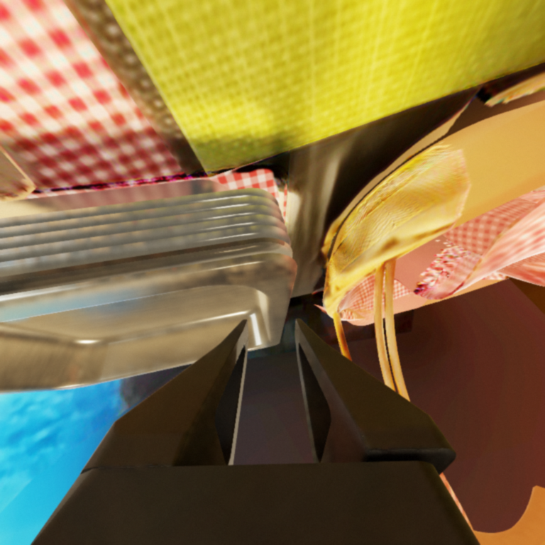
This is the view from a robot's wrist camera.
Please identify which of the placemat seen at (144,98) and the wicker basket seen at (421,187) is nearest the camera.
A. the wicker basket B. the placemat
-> B
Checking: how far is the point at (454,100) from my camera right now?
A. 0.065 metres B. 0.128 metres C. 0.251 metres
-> B
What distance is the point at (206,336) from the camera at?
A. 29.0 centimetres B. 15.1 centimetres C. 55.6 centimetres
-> A
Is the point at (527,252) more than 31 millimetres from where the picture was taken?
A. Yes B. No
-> A
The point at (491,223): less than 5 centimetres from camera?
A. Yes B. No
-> B
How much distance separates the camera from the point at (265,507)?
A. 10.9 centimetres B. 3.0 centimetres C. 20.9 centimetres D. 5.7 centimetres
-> B
